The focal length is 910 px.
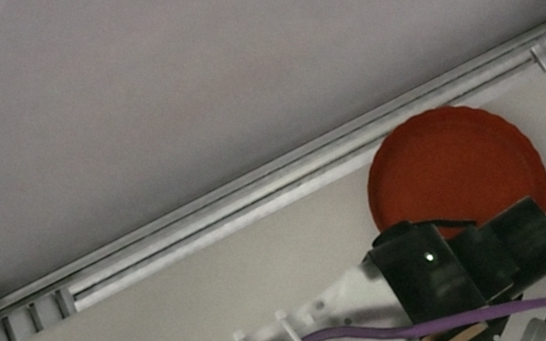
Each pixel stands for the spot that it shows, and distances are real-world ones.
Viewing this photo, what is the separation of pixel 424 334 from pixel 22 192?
456 mm

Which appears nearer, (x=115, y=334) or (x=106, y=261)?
(x=115, y=334)

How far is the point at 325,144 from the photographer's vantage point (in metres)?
1.03

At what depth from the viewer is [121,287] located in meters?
0.97

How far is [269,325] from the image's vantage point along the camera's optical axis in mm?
553

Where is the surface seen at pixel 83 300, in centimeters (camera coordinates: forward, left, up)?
(97.4, 19.8, -13.7)

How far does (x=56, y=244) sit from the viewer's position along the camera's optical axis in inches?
39.09

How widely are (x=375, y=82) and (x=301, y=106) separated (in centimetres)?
9.4

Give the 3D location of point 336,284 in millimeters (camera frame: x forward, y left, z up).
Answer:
(573, -40, -72)

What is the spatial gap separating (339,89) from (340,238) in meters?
0.16

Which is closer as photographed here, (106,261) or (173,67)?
(173,67)

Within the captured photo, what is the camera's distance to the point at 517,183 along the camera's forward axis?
88.6cm

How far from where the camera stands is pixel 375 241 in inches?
24.20

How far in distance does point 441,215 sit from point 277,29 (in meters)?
0.25

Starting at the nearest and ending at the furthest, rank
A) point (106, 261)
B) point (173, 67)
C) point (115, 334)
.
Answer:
point (173, 67)
point (115, 334)
point (106, 261)

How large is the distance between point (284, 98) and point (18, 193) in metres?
0.28

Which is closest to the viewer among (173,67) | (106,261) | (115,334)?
(173,67)

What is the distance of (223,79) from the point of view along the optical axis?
33.23 inches

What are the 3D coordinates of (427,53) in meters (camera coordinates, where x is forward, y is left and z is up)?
(0.997, -0.171, 0.130)

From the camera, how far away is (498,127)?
0.90 metres

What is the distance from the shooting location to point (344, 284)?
57.1 centimetres

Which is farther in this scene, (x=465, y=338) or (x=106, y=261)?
(x=106, y=261)

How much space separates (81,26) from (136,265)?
14.64 inches
